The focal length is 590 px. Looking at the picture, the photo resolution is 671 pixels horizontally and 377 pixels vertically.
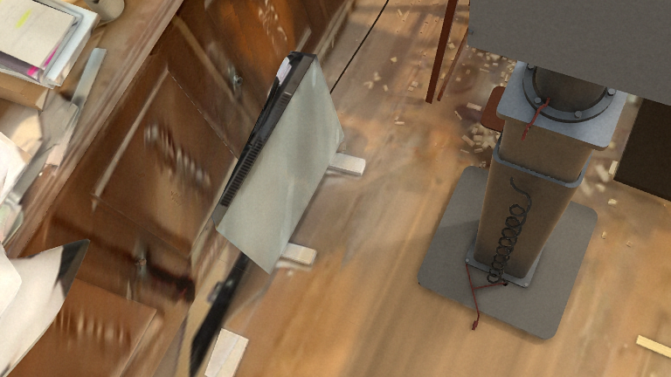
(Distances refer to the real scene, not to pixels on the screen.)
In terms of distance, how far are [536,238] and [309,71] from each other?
703 mm

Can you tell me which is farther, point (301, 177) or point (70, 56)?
point (301, 177)

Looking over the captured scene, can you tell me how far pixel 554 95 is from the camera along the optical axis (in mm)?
854

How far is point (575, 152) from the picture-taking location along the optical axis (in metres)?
0.927

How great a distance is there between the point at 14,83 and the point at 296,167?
2.536ft

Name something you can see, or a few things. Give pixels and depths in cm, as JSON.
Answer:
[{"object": "pale grey rectangular panel", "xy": [259, 192], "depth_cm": 153.8}]

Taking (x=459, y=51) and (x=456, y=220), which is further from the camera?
(x=459, y=51)

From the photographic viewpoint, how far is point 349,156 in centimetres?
196.0

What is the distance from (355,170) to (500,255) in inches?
26.95

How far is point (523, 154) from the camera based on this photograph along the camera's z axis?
1014mm

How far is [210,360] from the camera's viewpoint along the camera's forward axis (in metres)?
1.821

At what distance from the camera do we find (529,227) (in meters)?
1.290

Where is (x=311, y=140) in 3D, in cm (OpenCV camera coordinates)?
(-7.1, -14.1, 173.2)

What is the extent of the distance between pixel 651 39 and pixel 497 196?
61.9cm

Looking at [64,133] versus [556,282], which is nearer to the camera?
[64,133]

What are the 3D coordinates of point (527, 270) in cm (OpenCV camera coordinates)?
(52.9, 22.8, 162.0)

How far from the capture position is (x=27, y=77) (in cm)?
111.5

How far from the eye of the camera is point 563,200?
108.7cm
